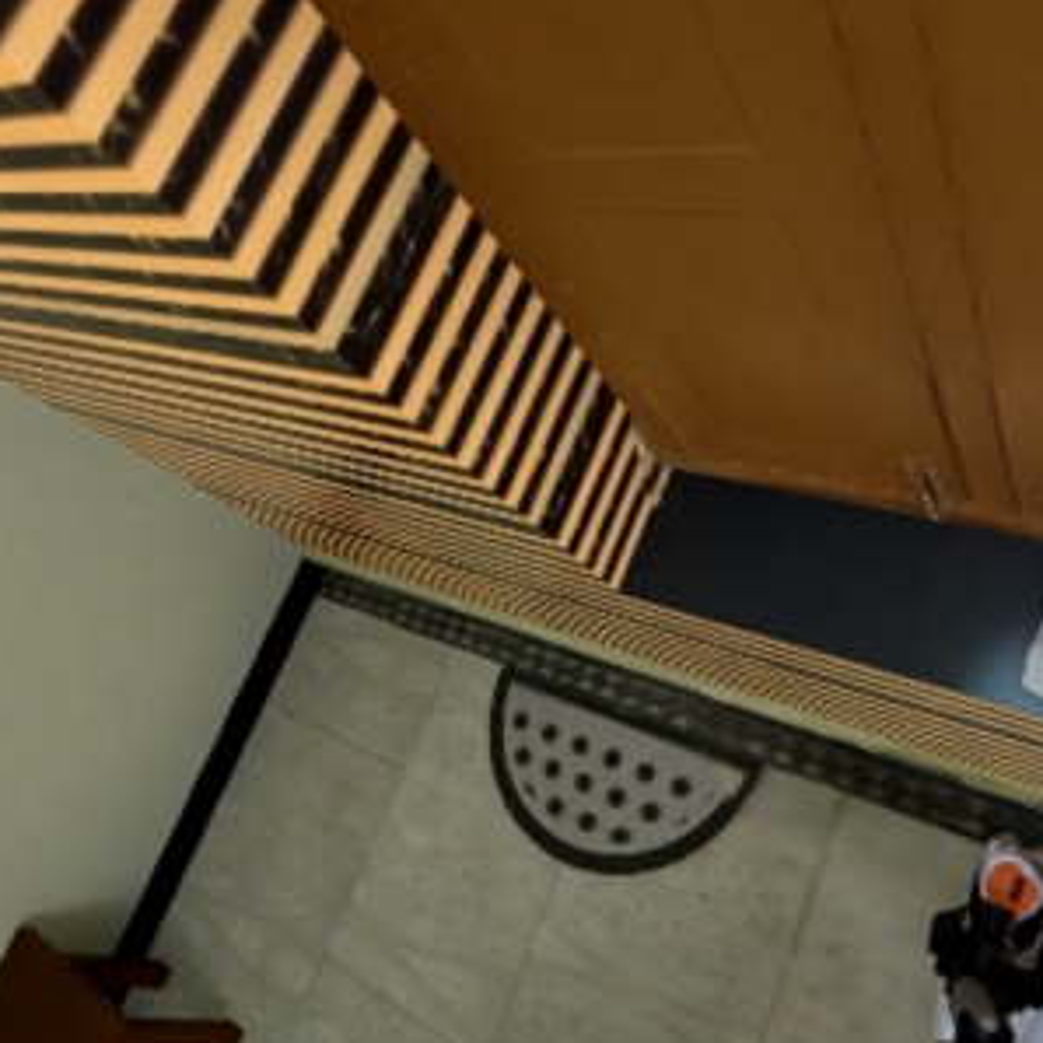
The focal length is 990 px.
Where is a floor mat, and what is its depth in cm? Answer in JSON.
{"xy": [617, 771], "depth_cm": 207.2}
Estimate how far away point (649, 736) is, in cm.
206.6
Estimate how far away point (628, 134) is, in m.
0.803
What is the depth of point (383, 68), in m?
0.857
